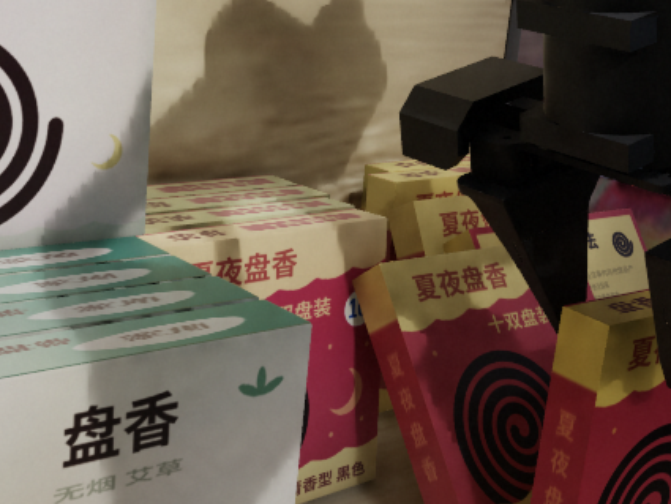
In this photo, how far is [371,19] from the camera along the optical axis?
2.104 feet

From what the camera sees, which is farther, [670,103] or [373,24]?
[373,24]

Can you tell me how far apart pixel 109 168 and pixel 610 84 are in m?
0.19

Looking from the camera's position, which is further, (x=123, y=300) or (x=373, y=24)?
(x=373, y=24)

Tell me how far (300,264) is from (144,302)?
0.14 metres

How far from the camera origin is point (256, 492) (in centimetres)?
39.3

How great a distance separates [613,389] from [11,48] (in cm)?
25.5

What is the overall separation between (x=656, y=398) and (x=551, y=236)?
0.08 m

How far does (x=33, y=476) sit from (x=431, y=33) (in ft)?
1.36

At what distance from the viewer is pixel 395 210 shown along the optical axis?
62.4 cm

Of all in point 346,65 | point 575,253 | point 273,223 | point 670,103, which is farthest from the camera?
point 346,65

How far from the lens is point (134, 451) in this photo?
1.165ft

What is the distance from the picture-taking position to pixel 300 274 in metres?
0.52

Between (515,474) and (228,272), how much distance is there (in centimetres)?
16.0

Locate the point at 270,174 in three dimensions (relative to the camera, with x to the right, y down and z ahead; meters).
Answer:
(-0.035, -0.042, 0.624)

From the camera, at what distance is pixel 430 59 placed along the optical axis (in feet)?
2.23

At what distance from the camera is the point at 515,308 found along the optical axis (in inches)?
22.27

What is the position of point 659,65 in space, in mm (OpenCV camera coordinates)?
(103, -60, 375)

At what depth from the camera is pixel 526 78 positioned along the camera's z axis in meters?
0.46

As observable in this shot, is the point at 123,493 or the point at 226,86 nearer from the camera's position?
the point at 123,493

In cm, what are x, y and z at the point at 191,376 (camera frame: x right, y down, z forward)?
(-4.5, 3.9, 36.1)

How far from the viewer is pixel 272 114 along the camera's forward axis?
614mm

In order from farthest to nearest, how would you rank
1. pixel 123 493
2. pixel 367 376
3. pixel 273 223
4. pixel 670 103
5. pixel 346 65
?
pixel 346 65, pixel 367 376, pixel 273 223, pixel 670 103, pixel 123 493
